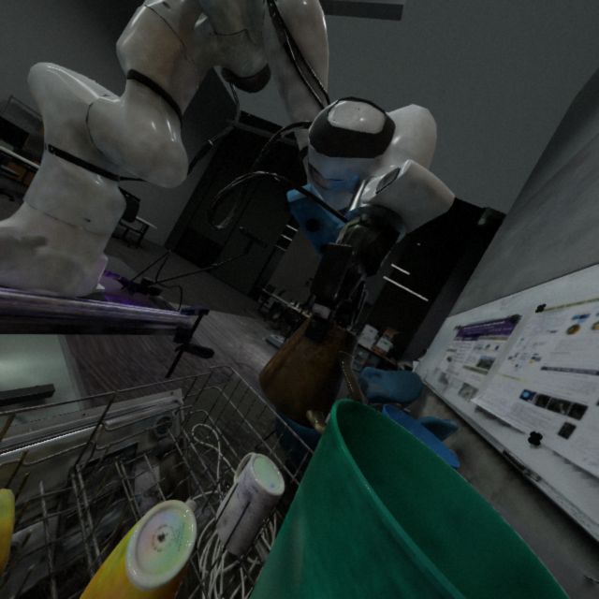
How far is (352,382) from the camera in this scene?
174 millimetres

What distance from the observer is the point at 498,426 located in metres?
1.09

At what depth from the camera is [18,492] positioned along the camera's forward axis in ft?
0.64

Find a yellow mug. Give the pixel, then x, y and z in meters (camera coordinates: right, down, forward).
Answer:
[158,575], at (-0.131, 0.256, 0.166)

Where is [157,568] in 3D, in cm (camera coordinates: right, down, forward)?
(-13.4, 25.5, 16.9)

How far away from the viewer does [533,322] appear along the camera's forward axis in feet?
4.18

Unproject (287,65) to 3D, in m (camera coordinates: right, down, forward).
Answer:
(-0.019, -0.387, 0.296)

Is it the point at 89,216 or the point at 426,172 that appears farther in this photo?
the point at 89,216

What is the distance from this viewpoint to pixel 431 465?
10.5 cm

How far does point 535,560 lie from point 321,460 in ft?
0.27

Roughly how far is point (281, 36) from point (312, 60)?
0.06 m

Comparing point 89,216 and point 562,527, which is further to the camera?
point 562,527

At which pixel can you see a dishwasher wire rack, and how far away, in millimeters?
(259,550), 353 millimeters

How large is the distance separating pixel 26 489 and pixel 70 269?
361 mm

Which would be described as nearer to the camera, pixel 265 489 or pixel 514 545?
pixel 514 545

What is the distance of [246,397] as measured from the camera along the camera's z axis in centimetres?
159.5

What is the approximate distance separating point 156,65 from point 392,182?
480 millimetres

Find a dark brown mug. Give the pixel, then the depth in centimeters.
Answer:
(286, 378), 18.9 centimeters

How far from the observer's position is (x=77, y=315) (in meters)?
0.37

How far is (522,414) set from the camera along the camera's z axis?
98.0 centimetres
